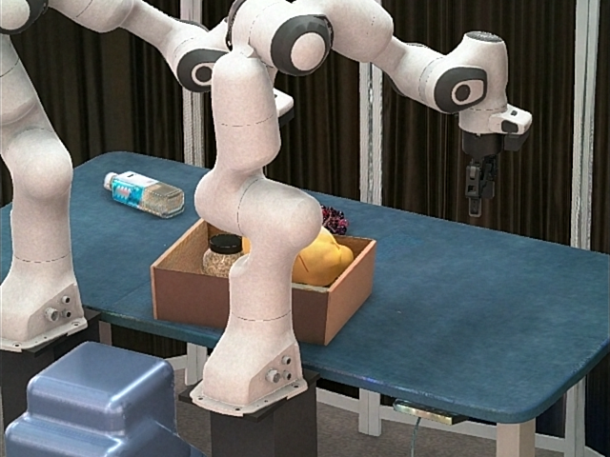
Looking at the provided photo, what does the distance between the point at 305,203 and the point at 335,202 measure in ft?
3.21

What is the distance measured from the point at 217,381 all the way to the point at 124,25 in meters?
0.71

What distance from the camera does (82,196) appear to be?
5.17 m

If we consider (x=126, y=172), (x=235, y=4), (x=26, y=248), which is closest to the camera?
(x=235, y=4)

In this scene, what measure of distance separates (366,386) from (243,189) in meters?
0.45

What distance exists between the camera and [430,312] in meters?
4.61

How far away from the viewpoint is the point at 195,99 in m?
5.67

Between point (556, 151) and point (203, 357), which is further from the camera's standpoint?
point (203, 357)

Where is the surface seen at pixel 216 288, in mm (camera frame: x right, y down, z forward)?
(-166, 112, 4523)

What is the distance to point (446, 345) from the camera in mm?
4475

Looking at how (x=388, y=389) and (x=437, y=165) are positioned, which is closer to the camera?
(x=388, y=389)

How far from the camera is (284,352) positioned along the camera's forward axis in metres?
4.28

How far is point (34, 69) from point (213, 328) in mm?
1186

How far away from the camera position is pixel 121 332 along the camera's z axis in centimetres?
584.6

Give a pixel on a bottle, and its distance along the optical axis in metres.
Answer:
(132, 188), 5.089 metres

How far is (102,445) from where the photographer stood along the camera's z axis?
4.24m

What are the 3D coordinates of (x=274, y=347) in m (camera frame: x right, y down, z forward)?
(-0.055, 0.211, 4.265)

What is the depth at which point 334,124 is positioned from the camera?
546.0 cm
